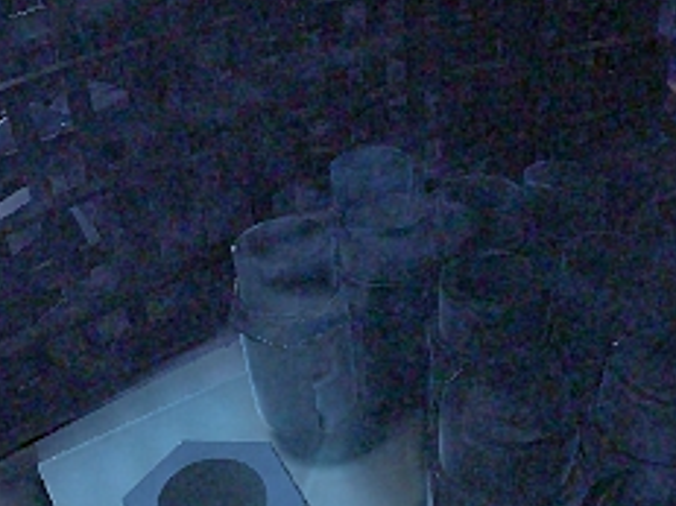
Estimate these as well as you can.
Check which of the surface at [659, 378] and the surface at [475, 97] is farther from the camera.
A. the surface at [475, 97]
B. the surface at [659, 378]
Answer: A.
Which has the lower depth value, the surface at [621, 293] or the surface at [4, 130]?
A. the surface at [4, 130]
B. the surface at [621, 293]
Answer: B.
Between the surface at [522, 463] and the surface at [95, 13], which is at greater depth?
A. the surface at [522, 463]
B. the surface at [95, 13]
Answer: B.
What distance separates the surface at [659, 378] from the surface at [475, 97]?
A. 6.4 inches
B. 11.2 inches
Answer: A.
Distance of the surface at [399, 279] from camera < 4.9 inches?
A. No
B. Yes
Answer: A.
